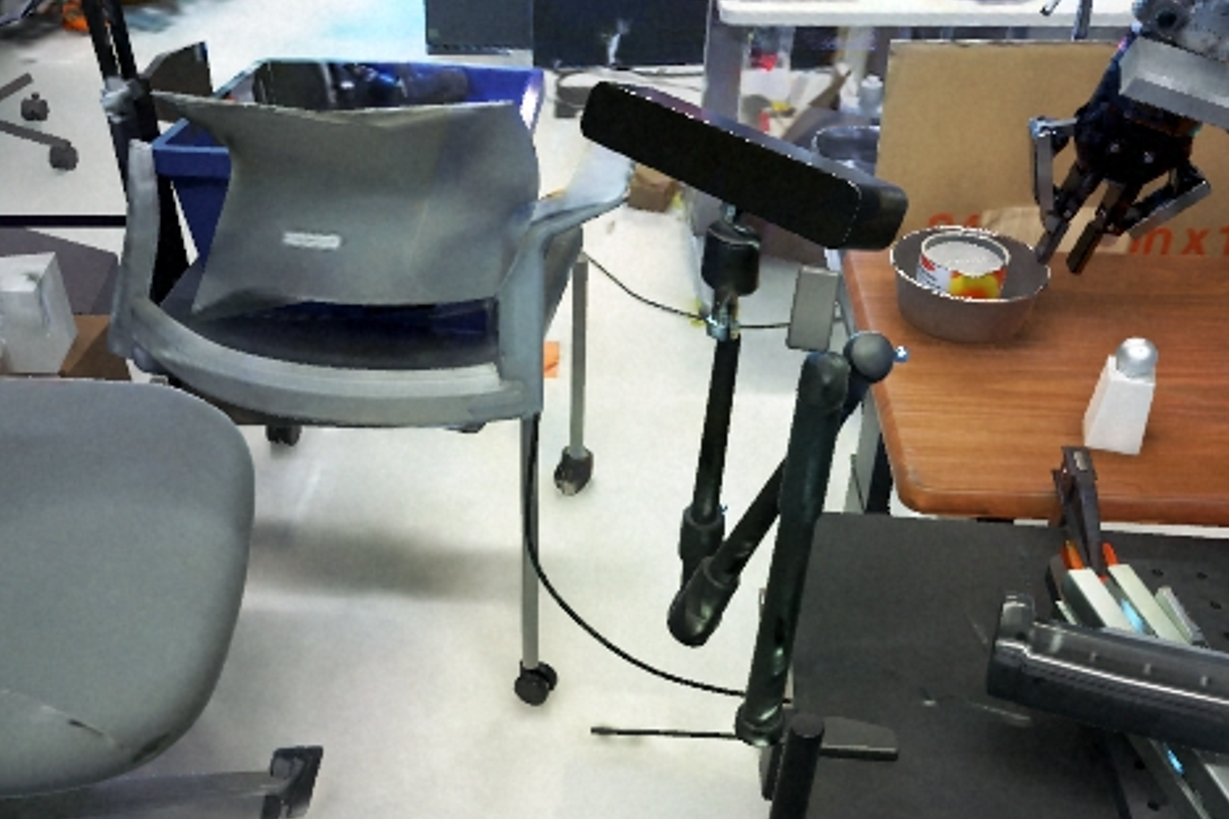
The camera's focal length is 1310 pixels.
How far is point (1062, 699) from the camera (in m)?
0.636
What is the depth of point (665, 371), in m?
2.447
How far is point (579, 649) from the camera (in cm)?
186.8
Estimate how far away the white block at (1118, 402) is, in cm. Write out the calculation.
True size ≈ 8.1 cm
Edge pixels: (1107, 451), (1134, 339)
Apparent size = √((1134 - 1107)² + (451 - 339)²) = 115 px
Distance from the camera = focal length × true size / apparent size = 1310 × 8.1 / 115 = 92.3 cm
